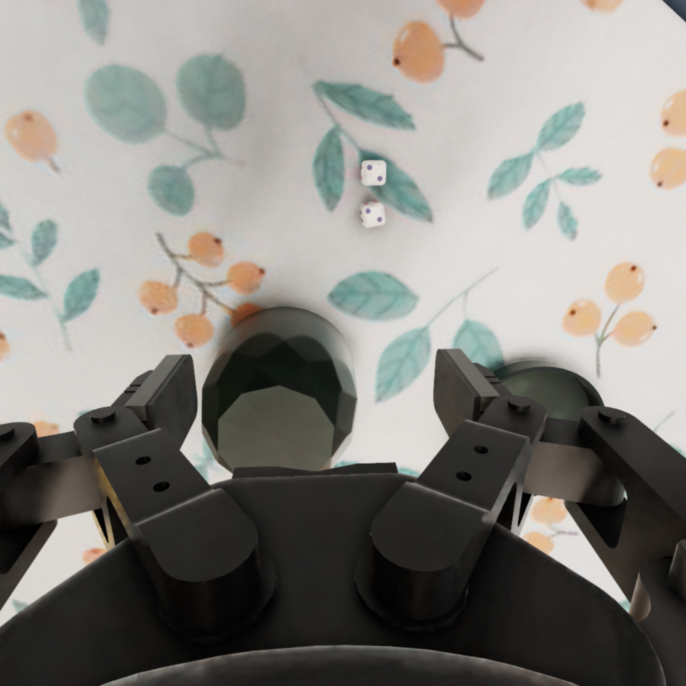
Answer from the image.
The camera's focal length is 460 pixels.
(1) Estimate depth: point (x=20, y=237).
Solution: 22.1 cm
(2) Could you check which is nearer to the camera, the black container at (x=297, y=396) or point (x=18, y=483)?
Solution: point (x=18, y=483)
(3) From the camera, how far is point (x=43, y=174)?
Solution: 21.2 cm
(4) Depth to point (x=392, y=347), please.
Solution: 25.3 cm
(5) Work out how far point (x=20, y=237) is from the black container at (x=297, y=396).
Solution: 16.0 cm
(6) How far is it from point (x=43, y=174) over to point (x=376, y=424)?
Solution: 21.1 cm
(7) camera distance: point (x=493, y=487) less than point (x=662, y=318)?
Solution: yes
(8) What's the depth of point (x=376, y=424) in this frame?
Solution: 27.0 cm
